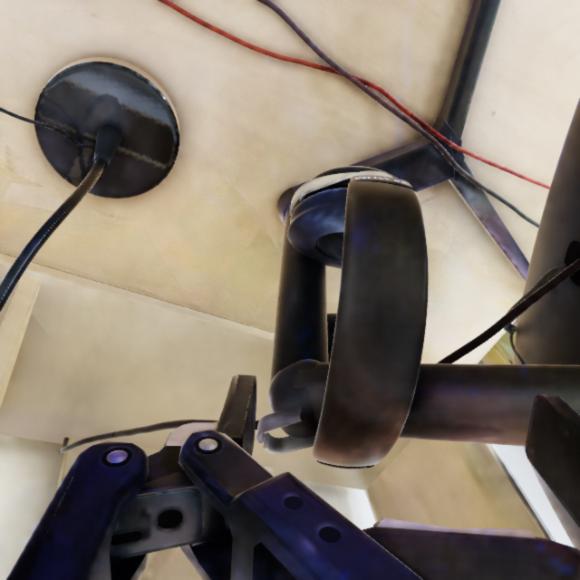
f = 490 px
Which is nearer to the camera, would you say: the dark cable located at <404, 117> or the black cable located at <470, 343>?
black cable
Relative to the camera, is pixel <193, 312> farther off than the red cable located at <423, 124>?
Yes
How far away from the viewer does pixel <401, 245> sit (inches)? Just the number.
9.9
